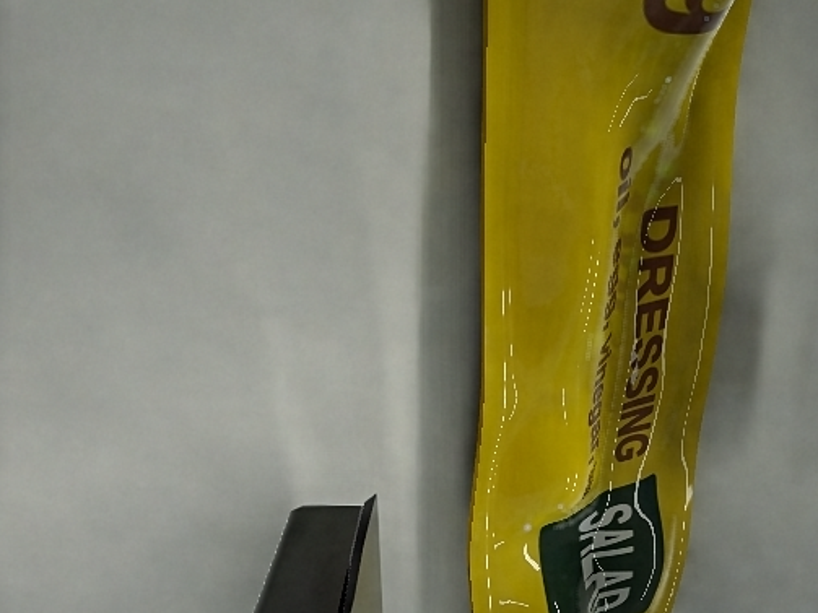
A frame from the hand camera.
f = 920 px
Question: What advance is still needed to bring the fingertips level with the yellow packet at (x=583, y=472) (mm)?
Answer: 5 millimetres

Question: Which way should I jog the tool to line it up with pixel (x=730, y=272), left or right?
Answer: right

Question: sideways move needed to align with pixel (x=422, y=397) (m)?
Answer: left by 0.019 metres

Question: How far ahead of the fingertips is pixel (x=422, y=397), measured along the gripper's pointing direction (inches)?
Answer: 0.6 inches

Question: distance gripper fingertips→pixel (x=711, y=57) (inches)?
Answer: 1.8 inches

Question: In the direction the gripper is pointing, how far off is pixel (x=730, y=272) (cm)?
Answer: 1.6 centimetres

